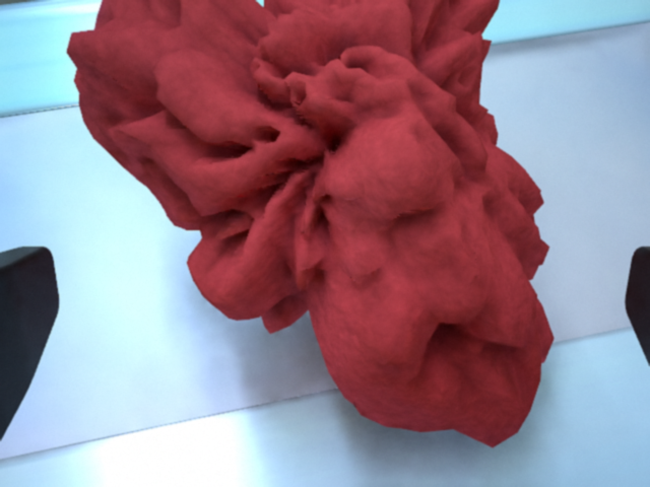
depth margin the spot at (178, 386) over the spot at (522, 373)	3.4 centimetres
3D distance between the spot at (309, 459) and the red cloth at (279, 130)	8.6 centimetres
estimated 3D distance, the spot at (539, 389) to the spot at (417, 141)	9.4 centimetres
distance the spot at (178, 386) to the spot at (522, 373)	9.3 centimetres
the red cloth at (279, 130) z-depth	15.1 centimetres
Euclidean the spot at (258, 312)–the spot at (117, 33)	6.9 centimetres
